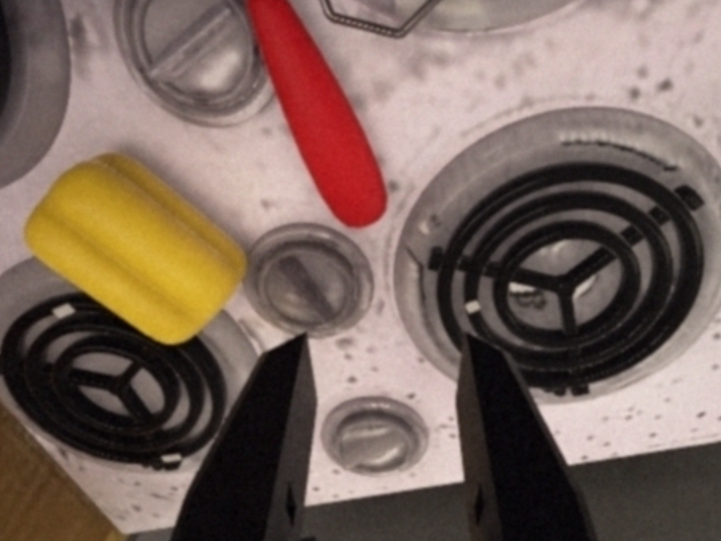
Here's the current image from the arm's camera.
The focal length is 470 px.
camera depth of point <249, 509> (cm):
7.0
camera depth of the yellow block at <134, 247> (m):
0.159
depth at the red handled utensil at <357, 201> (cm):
16.9
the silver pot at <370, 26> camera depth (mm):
124
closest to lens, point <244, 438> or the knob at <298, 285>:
point <244, 438>
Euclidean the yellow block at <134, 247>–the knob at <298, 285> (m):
0.058
